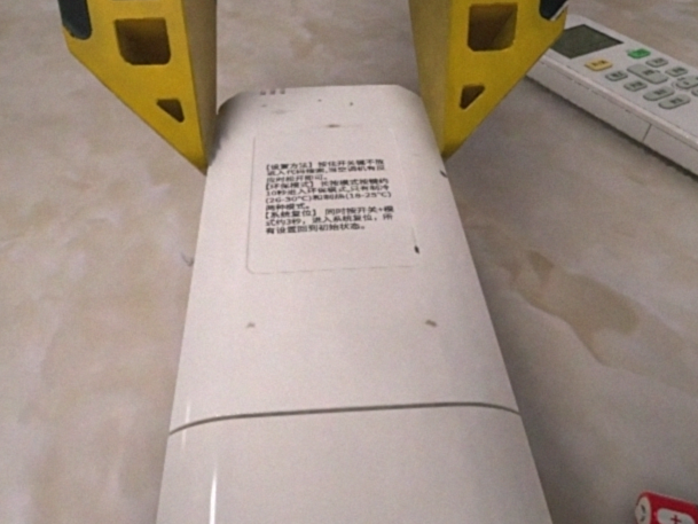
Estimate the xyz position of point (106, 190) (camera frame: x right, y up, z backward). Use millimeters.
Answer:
(-97, 28, -206)

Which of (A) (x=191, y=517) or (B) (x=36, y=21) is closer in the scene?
(A) (x=191, y=517)

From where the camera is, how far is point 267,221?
102 millimetres

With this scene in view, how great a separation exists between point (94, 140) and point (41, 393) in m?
0.127

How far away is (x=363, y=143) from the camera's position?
118 mm

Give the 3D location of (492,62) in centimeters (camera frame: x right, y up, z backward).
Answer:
(3.1, 4.3, -11.5)

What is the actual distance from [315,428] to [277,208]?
0.150 ft

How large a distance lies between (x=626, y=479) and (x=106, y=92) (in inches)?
10.48

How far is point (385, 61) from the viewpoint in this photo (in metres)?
0.286

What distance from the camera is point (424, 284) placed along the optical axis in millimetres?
93

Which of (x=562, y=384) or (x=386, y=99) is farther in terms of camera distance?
(x=562, y=384)

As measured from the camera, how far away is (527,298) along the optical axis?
0.173m

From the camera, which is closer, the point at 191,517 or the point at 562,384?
the point at 191,517

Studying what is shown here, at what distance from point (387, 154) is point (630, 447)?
3.87 inches

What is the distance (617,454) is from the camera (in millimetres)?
138

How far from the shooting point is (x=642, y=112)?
0.731ft

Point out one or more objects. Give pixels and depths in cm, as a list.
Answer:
- white remote control [306,185]: 10.9 cm

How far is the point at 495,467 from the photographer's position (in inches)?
2.89
